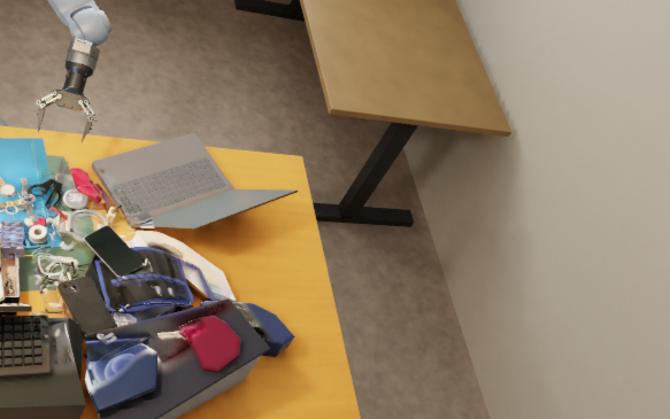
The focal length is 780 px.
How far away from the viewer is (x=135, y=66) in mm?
3419

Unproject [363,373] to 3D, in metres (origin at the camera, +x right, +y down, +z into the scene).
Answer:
(0.108, 0.617, 2.917)

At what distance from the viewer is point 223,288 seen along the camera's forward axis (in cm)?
198.7

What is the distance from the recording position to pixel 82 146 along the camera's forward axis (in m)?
2.119

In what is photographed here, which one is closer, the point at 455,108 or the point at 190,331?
the point at 190,331

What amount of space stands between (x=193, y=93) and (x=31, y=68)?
0.679m

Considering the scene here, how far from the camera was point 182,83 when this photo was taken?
136.46 inches

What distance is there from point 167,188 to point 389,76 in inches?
42.28

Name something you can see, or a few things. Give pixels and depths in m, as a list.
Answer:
- grey laptop [139, 178]: 2.103 m
- dark rectangular box [61, 385]: 1.599 m
- black keyboard [12, 352]: 1.582 m
- blue packaging [120, 380]: 1.655 m
- long dark box [175, 370]: 1.713 m

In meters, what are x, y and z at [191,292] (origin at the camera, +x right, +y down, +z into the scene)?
(-0.366, 0.211, 1.974)

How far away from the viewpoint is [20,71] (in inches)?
124.16

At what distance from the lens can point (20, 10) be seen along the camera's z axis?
11.006 feet

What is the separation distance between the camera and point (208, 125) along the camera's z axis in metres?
3.373

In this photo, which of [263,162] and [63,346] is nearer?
[63,346]

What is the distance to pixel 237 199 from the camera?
2098 millimetres

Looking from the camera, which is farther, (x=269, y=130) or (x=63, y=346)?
(x=269, y=130)

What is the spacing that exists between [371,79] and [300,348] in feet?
3.839

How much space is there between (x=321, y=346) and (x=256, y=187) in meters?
0.523
